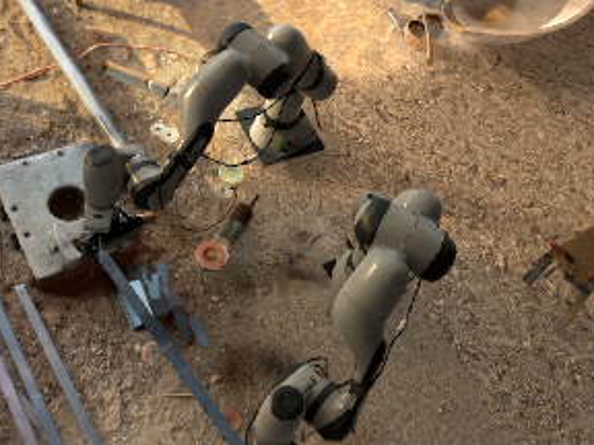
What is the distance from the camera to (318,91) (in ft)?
6.183

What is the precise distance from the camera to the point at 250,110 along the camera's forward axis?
7.363ft

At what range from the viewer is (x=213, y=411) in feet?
5.549

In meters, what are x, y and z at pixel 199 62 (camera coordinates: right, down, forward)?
(-0.345, -0.563, 2.326)

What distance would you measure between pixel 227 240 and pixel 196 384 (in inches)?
17.06

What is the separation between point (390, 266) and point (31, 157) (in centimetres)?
112.7

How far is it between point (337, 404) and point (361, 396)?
0.060m

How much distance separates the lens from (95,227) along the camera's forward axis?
1564mm

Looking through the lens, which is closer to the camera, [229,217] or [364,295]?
[364,295]

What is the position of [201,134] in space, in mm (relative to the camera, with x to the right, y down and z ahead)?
(-219, -200, 1520)

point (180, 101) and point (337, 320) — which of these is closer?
point (337, 320)

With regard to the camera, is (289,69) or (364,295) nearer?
(364,295)

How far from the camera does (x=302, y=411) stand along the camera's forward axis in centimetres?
138.5

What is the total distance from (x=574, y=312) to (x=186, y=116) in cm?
138.8

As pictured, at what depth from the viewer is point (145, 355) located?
1784mm

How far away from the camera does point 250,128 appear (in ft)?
7.227

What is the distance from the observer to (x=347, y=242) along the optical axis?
2029mm
